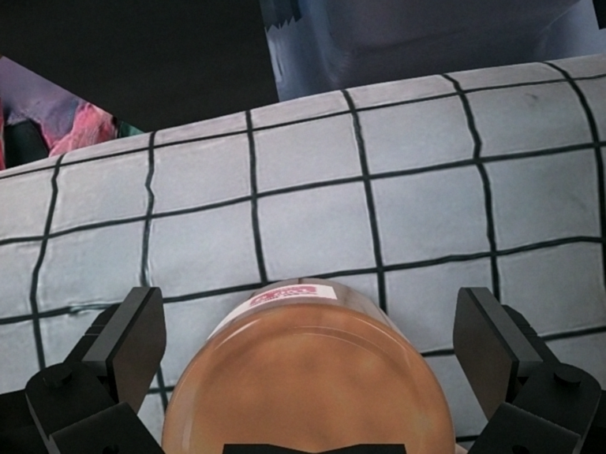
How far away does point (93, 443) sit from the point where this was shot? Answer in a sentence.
The camera is 7.4 centimetres from point (93, 443).
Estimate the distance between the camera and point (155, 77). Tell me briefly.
Around 34.6 centimetres.
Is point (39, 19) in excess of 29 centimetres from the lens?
No.
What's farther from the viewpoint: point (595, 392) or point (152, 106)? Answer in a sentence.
Point (152, 106) is the more distant one.
